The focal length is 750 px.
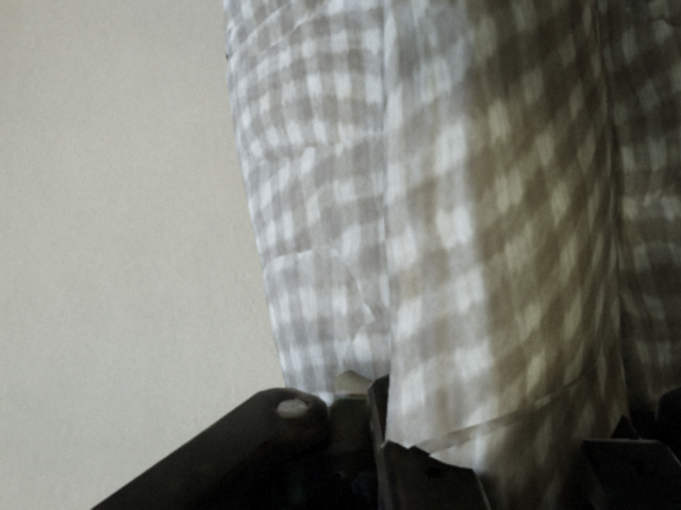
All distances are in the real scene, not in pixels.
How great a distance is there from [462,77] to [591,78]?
2.6 centimetres

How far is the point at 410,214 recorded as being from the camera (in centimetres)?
10.0

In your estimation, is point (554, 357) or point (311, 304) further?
point (311, 304)

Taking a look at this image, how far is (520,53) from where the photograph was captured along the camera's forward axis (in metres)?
0.102

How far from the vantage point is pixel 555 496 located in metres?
0.100

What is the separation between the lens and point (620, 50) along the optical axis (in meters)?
0.144

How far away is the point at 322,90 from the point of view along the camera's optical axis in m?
0.150

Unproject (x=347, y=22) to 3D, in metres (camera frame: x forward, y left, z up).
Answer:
(0.151, -0.001, 0.047)

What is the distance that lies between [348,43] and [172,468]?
8.9 centimetres

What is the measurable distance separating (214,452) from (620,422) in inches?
2.39

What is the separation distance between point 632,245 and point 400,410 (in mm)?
65

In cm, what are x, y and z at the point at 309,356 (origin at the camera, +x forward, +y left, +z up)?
(15.3, 0.6, -2.1)

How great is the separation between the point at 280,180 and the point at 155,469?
7.3 centimetres

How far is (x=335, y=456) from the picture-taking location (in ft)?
0.384

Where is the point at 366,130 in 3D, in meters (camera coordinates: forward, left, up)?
(0.145, -0.005, 0.024)

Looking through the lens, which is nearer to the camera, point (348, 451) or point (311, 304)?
point (348, 451)

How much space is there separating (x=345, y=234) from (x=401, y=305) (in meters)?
0.045

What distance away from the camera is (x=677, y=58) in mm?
144

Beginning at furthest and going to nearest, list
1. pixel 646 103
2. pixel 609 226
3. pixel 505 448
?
pixel 646 103 > pixel 609 226 > pixel 505 448

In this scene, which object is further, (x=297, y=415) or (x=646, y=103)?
(x=646, y=103)

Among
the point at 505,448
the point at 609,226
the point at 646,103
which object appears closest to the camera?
the point at 505,448

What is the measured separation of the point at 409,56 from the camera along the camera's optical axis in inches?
3.98

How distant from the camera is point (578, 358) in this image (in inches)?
4.09
